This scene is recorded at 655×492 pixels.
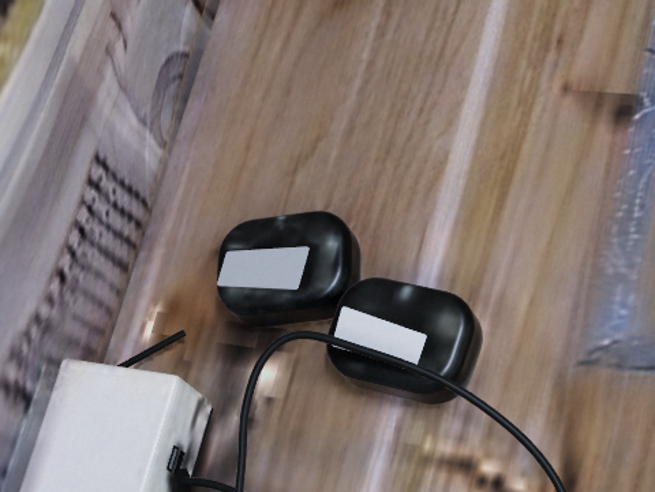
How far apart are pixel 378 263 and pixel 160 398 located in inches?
5.43

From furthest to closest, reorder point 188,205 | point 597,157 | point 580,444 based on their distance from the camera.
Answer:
point 188,205 → point 597,157 → point 580,444

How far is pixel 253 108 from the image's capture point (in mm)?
1017

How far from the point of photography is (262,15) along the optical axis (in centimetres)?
104.1

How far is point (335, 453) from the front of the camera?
914 millimetres

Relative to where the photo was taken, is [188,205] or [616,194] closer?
[616,194]

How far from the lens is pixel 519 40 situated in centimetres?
97.6

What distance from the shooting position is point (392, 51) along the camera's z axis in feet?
3.282

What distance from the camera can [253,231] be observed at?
37.36 inches

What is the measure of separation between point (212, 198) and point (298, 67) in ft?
0.296

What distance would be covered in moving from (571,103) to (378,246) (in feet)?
0.418

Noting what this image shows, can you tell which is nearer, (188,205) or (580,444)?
(580,444)

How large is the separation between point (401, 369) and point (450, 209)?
0.104 metres

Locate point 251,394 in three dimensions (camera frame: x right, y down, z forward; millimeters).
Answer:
(-38, 74, 897)

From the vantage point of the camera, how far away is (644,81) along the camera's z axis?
3.082 ft

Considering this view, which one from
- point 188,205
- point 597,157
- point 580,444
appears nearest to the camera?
point 580,444

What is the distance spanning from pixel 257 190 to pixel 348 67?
3.43 inches

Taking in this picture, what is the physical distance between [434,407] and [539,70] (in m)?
0.195

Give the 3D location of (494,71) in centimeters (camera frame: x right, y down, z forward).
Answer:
(9.1, -9.5, 97.3)

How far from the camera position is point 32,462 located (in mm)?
917

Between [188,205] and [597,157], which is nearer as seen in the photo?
[597,157]

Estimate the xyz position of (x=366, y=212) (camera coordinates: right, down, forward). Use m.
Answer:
(0.021, -0.018, 0.964)

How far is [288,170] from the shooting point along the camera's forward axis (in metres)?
0.992
